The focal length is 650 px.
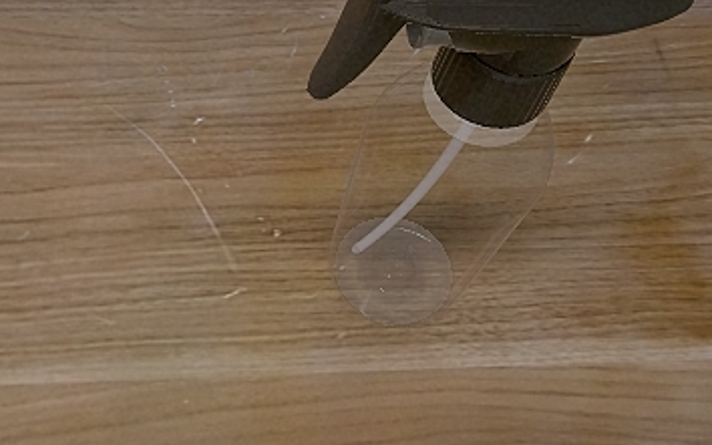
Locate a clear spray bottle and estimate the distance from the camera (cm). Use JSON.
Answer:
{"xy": [445, 168], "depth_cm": 18.8}

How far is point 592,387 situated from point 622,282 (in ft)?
0.18

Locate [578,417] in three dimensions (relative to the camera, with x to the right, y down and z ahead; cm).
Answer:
(9.0, 8.1, 27.7)

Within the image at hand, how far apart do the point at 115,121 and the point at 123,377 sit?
0.13 m

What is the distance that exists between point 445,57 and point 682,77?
0.26m

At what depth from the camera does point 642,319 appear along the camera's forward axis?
305 mm

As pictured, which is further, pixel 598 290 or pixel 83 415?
pixel 598 290

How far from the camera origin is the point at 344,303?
285 mm

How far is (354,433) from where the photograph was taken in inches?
10.14

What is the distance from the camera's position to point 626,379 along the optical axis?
0.949ft

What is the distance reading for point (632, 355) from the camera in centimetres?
29.5

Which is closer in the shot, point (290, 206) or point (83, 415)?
point (83, 415)

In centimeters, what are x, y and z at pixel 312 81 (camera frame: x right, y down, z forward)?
(-1.2, -3.7, 17.5)

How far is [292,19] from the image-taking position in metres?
0.36

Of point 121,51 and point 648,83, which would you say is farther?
point 648,83

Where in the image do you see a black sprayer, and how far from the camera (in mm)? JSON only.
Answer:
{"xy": [509, 19], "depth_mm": 148}

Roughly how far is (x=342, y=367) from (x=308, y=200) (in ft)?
0.27

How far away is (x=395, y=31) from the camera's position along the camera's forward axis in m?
0.15

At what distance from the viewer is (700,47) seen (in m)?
0.39
